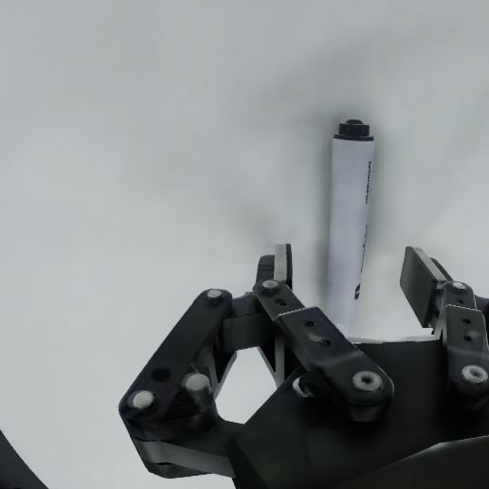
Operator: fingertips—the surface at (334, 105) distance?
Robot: 72 mm.
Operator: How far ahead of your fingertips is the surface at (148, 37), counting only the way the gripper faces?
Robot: 9 mm.
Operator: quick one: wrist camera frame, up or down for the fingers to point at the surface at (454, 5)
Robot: Up.
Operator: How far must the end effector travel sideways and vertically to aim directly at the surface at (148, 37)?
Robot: Left by 90 mm / up by 107 mm.
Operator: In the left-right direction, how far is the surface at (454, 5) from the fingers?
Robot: Right by 48 mm.
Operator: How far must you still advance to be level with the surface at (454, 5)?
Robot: 9 mm.
